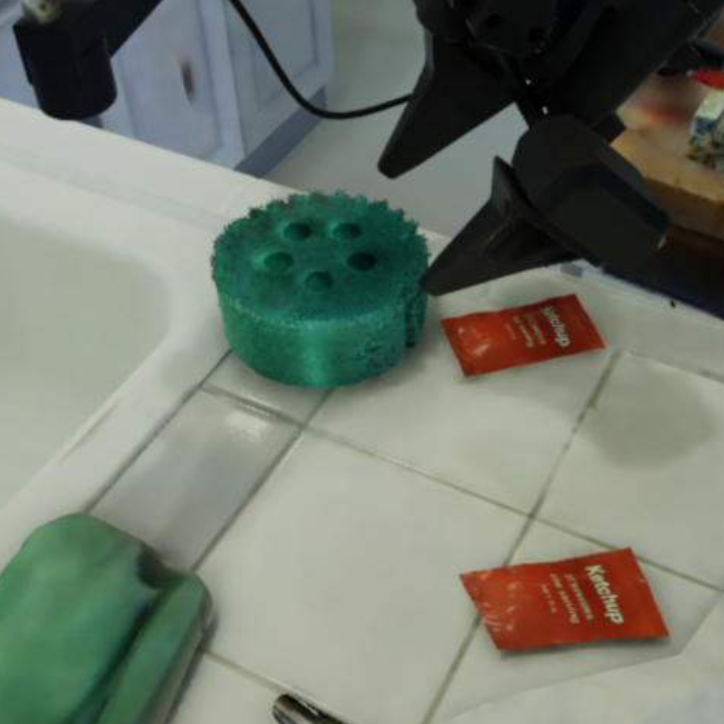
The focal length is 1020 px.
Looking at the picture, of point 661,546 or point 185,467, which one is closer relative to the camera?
point 661,546

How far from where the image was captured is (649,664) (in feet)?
1.208

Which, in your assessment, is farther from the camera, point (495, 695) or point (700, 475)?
point (700, 475)

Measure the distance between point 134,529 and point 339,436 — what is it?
9.6 cm

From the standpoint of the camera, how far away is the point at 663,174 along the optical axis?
26.17 inches

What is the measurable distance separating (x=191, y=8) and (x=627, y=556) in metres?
1.526

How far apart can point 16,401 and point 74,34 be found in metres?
0.341

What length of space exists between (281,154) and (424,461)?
5.962 feet

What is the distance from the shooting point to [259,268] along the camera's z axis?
1.560ft

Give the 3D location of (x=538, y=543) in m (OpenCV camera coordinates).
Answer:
(0.071, 0.073, 0.412)

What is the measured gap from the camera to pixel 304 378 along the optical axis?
0.473m

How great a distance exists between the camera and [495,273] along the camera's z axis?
43.4 cm

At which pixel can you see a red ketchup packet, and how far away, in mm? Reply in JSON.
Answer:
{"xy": [579, 615], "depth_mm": 382}

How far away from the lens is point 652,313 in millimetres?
498

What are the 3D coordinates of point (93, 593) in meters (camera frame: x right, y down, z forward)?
(-0.100, 0.087, 0.388)

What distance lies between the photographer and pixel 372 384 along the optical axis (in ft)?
1.566

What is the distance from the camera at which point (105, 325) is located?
587 millimetres

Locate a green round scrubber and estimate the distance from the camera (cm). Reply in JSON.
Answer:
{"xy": [322, 313], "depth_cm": 45.3}

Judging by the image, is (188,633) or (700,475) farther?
(700,475)
